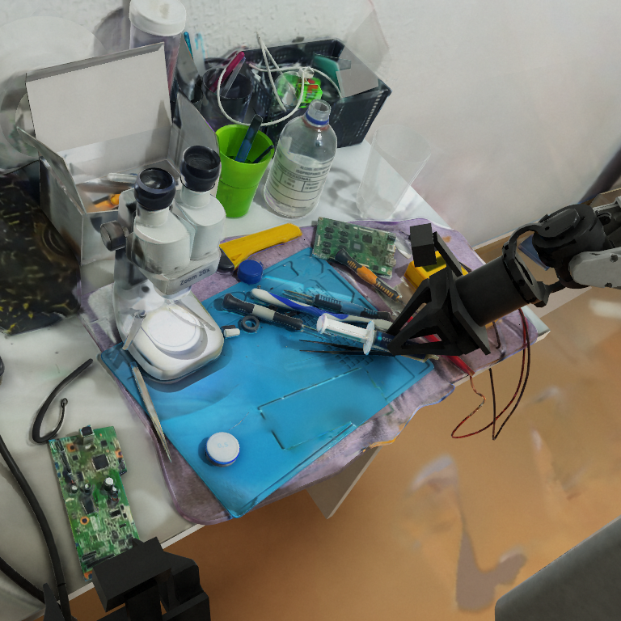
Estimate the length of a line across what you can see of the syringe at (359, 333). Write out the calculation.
Physical size ≈ 8.1 cm
Edges: (321, 315), (387, 346)
Size in the image = sqrt((387 - 321)^2 + (346 - 315)^2) = 73 px
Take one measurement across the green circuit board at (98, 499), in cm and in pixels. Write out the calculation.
Physical size ≈ 5.5 cm
Edges: (65, 508), (125, 493)
Size in the image = sqrt((125 - 65)^2 + (508 - 493)^2) = 62 px
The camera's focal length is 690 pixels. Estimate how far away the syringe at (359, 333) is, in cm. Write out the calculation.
Distance from the camera = focal length * physical size / size in the image = 690 * 8.1 / 73 = 76.6 cm
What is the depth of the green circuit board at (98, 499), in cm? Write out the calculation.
Distance from the camera = focal length * physical size / size in the image = 690 * 5.5 / 62 = 61.2 cm
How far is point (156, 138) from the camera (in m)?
0.90
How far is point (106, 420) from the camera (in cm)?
70.6
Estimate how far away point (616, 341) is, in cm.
215.9
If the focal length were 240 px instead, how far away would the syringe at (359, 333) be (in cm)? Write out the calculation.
Distance from the camera = focal length * physical size / size in the image = 240 * 8.1 / 73 = 26.6 cm
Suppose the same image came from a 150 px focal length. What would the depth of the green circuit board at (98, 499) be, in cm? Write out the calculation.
Distance from the camera = focal length * physical size / size in the image = 150 * 5.5 / 62 = 13.3 cm
